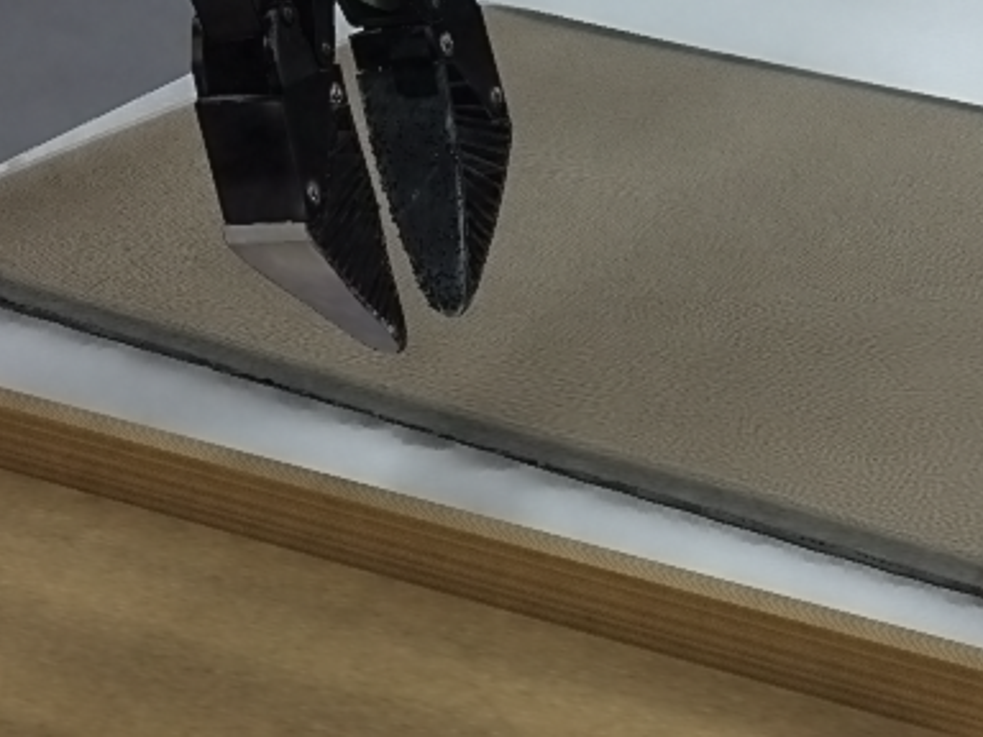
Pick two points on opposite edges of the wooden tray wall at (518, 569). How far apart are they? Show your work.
Physical size: about 1.9 cm
Edges: (507, 611), (530, 527)
Size in the image = sqrt((530 - 507)^2 + (611 - 527)^2) = 87 px
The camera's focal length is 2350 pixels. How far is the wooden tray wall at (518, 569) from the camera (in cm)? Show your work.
Distance from the camera = focal length * physical size / size in the image = 2350 * 1.9 / 87 = 51.3 cm
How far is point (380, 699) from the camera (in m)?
0.480
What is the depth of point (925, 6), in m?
1.021
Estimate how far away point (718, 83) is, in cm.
88.9
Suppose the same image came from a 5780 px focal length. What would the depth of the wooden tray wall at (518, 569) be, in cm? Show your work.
Distance from the camera = focal length * physical size / size in the image = 5780 * 1.9 / 87 = 126.2 cm
